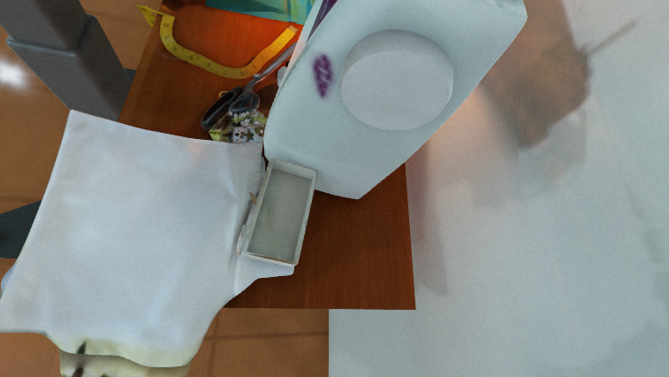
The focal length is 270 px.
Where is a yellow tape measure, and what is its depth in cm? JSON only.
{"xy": [196, 61], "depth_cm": 42.2}
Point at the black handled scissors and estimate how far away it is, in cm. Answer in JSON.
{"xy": [239, 101], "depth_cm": 38.1}
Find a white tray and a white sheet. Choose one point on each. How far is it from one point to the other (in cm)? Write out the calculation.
White tray: pixel (288, 218), depth ≈ 33.1 cm
White sheet: pixel (117, 253), depth ≈ 26.4 cm
Offset in the image plane ≈ 15.6 cm
Depth offset = 33.1 − 26.4 = 6.7 cm
Distance = √(offset in the image plane² + depth offset²) = √(15.6² + 6.7²) = 17.0 cm
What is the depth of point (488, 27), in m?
0.158
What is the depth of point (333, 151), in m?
0.295
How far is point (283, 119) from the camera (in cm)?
27.2
